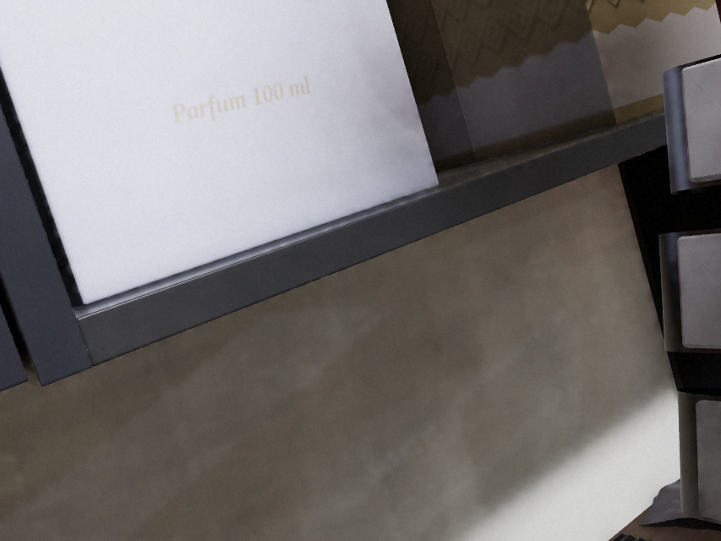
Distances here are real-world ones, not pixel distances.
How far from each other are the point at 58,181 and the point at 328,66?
0.304 feet

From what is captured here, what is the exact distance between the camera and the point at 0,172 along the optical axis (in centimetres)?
16.3

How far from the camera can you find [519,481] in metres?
0.598

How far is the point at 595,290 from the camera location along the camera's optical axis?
665 millimetres

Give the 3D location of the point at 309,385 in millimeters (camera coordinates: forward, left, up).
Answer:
(498, 34, -76)

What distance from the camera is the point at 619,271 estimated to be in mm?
685

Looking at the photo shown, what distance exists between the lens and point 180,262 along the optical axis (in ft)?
0.683

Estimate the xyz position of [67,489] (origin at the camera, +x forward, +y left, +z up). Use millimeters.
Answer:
(408, 160, -120)

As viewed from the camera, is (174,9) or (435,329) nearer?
(174,9)

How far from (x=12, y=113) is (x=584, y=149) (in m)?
0.188

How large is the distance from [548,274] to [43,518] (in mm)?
421

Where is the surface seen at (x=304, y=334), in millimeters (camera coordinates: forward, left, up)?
(498, 37, -42)

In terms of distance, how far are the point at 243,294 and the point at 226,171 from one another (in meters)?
0.043

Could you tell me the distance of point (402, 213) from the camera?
0.224 meters

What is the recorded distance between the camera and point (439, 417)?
1.828 feet

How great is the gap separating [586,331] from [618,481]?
0.136 meters

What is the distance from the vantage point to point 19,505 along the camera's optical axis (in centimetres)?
39.4

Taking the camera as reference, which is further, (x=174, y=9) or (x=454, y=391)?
(x=454, y=391)

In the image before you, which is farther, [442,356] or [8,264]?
[442,356]

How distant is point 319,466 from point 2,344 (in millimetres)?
359

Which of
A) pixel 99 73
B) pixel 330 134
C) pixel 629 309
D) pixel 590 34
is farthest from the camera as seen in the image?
pixel 629 309

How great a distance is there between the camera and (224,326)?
466 mm

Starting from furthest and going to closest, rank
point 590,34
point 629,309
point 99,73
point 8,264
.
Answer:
point 629,309
point 590,34
point 99,73
point 8,264
